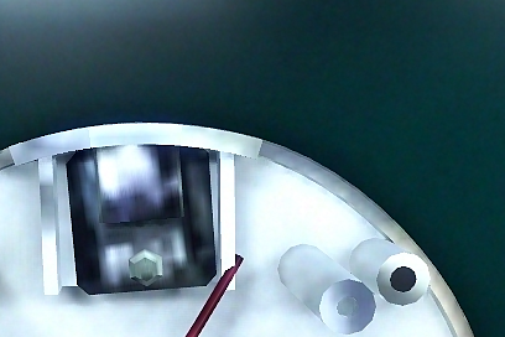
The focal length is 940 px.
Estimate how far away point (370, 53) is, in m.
0.11
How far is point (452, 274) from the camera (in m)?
0.11
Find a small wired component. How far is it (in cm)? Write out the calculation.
Location: (125, 192)
Edge pixels: (70, 222), (212, 211)
Size in the image = √((212 − 70)² + (222 − 211)²) = 142 px
Physical size ≈ 1.5 cm
Depth = focal length × physical size ÷ size in the image = 940 × 1.5 ÷ 142 = 9.9 cm
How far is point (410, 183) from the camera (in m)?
0.11
